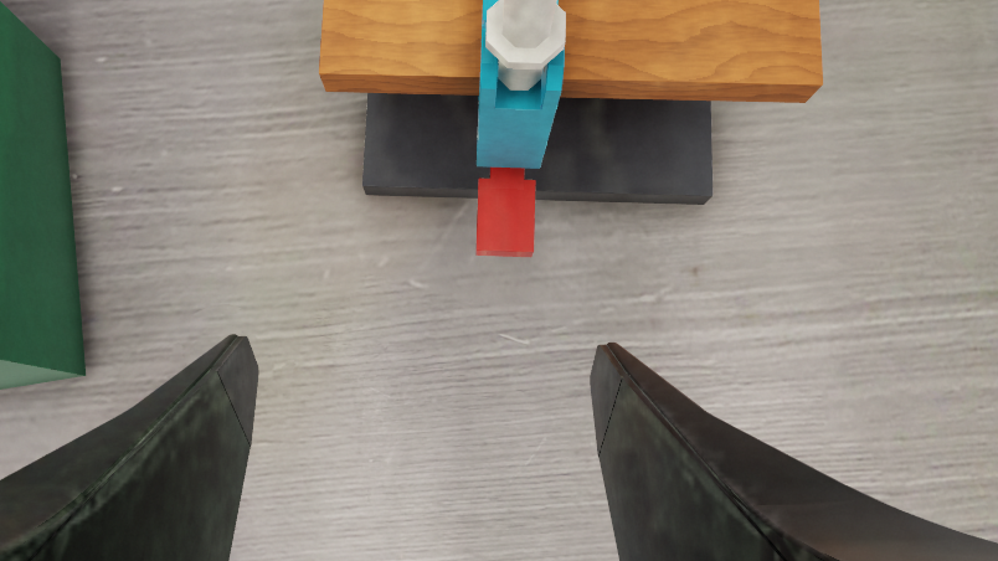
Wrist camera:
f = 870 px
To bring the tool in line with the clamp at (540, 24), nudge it right.
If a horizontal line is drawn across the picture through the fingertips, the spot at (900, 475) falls below it.
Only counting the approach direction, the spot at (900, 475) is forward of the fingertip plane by 0.08 meters.
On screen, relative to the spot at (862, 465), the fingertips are higher.
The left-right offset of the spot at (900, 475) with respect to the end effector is 0.20 meters right.
